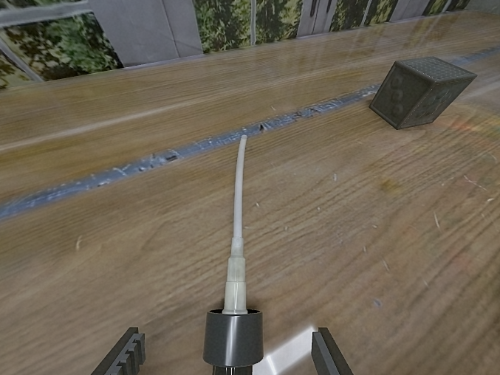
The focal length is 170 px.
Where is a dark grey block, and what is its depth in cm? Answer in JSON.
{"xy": [422, 88], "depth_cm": 18.0}
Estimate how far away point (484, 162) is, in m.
0.182
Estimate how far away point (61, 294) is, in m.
0.114
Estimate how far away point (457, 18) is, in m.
0.522
